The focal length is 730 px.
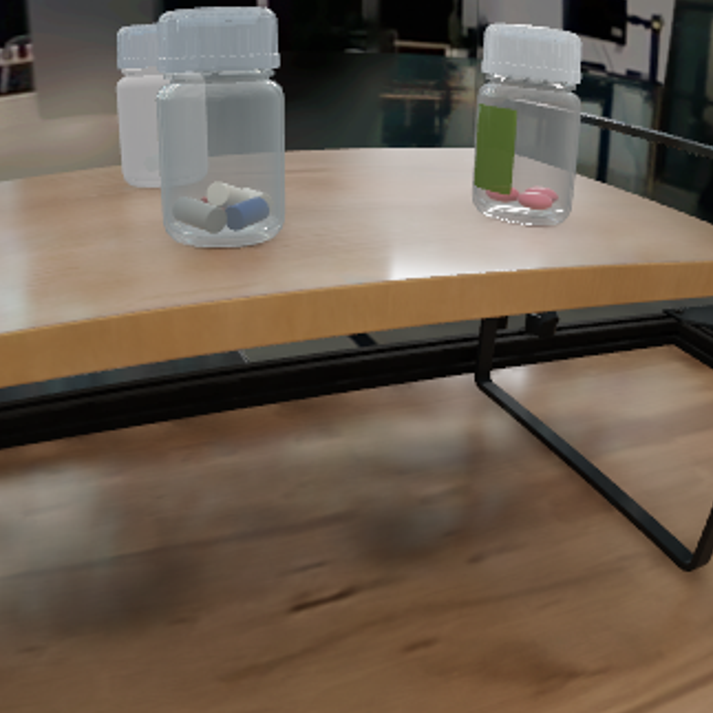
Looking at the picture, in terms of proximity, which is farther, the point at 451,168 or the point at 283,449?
the point at 283,449

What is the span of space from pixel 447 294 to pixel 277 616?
153 mm

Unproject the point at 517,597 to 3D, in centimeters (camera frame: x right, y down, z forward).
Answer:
(6.8, 9.6, 28.2)

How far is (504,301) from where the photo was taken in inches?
7.28

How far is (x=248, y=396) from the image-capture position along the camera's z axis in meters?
0.411

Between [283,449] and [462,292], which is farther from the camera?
[283,449]

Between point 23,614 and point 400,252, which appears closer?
point 400,252

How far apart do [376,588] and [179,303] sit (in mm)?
174

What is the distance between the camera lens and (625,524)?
1.085 feet

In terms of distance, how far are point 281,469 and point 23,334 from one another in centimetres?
23.1

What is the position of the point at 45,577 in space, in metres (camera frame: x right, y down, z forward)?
(-0.128, 0.091, 0.271)

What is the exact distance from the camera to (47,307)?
0.483 feet

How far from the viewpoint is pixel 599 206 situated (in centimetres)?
27.0

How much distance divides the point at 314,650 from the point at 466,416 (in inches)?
7.86

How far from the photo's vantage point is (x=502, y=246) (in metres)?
0.203

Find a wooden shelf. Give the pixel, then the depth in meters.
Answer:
(124, 281), 0.163 meters

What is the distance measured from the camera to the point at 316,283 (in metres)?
0.164

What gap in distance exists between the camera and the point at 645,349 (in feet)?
1.741
